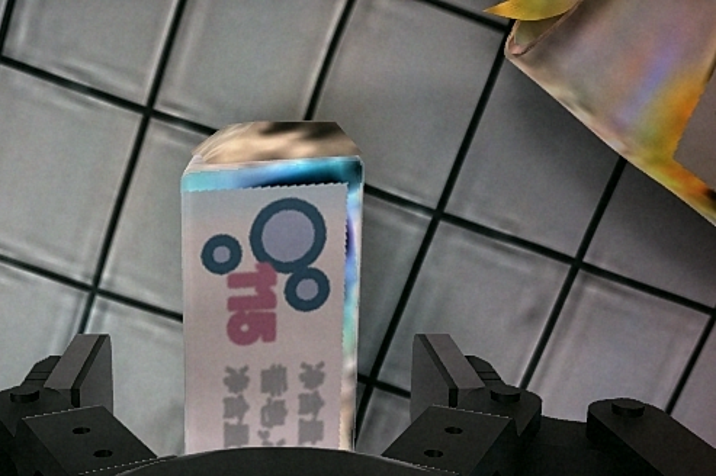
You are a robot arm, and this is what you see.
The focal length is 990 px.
The approach-axis offset between the TCP and the surface at x=262, y=134 is 0.8 cm.
Centering the claw on the surface at x=170, y=427 means moving it 2.3 cm left and 2.8 cm down.
Centering the tool tip on the surface at x=32, y=41 calls for a sideways translation of 5.4 cm left.
From the hand camera's perspective, the surface at x=32, y=41 is offset from the gripper centerline by 7.0 cm up.
Viewed through the wrist-mounted camera, the surface at x=262, y=134 is displaced vertically from the gripper's boresight by 5.1 cm up.
From the viewpoint of this photo, the surface at x=170, y=427 is 25.7 cm away.
For the fingertips to be even with the surface at x=32, y=41, the arm must advance 4.2 cm.
